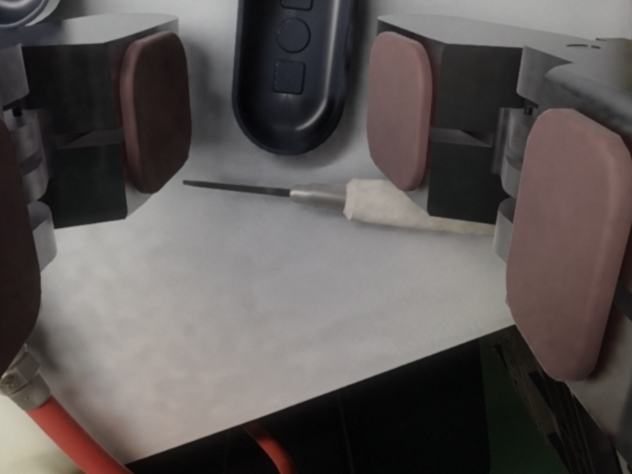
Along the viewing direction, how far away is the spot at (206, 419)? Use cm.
20.2 cm.

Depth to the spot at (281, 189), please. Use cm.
It's 16.4 cm away.

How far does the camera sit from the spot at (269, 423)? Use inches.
28.8 in, roughly.

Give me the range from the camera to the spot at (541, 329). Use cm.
7.4 cm.

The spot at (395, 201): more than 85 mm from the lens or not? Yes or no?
yes

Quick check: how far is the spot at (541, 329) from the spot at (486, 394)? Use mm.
1144 mm or so.

